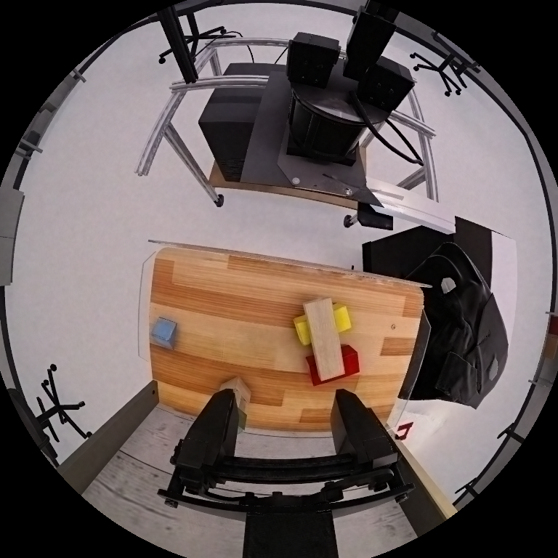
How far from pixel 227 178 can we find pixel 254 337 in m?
0.520

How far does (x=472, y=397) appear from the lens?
0.851 feet

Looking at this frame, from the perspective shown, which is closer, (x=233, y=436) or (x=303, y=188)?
(x=233, y=436)

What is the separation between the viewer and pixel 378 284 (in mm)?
248

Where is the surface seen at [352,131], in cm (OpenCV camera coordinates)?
(7.2, -14.5, 15.4)

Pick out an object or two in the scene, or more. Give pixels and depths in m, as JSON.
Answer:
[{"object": "blue block", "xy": [164, 333], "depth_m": 0.222}, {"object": "plain wood cube", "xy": [236, 382], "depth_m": 0.226}]

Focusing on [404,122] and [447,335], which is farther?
[447,335]

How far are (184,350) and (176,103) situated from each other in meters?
0.452

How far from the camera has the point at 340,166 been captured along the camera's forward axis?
22.3cm

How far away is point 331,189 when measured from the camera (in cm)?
22.3

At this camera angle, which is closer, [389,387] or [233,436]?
[233,436]

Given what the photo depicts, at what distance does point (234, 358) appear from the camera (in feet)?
0.794

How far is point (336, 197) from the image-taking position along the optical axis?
2.014ft

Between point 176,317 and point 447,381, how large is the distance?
468 mm

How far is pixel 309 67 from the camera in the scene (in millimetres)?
102

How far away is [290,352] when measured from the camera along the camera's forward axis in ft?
0.803

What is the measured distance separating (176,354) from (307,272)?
0.679 ft

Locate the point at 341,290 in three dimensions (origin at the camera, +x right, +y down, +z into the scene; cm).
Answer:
(7.8, 1.4, 24.6)
